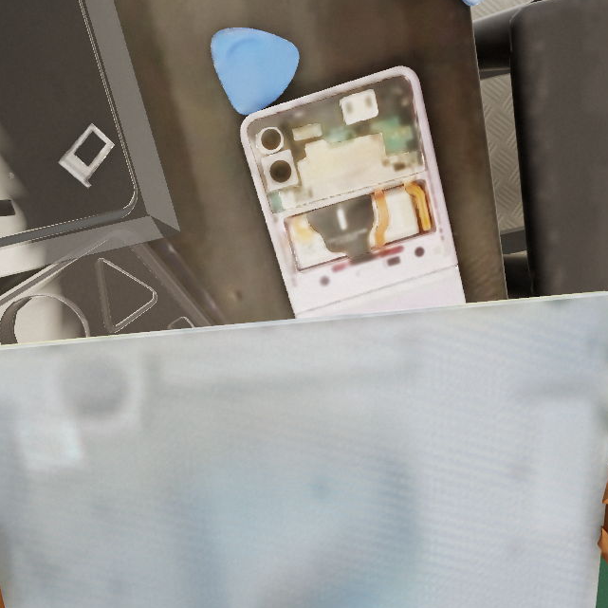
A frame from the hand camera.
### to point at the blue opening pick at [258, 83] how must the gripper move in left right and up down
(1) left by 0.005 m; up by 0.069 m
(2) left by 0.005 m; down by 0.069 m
1

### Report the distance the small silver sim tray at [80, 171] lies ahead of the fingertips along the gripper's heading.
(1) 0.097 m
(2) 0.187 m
2

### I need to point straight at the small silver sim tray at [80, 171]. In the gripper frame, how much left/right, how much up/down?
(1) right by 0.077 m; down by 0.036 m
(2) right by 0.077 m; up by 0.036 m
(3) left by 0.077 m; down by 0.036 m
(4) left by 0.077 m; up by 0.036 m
4

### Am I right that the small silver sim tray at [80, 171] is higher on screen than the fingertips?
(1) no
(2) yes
2

